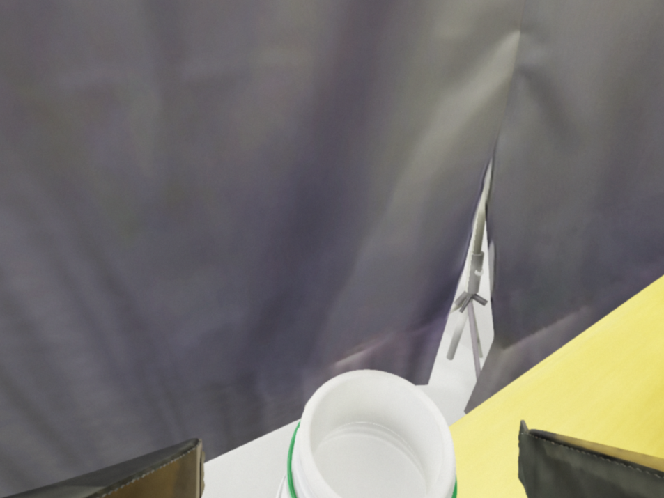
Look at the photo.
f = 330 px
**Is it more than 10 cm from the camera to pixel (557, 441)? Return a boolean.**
False

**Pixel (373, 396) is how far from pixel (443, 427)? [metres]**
0.021 m.

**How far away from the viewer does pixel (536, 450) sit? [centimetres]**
6.9 cm.

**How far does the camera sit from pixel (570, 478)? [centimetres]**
6.0 cm.

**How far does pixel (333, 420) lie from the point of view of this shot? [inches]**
3.6 in.

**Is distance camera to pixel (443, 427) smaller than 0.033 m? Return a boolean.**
False

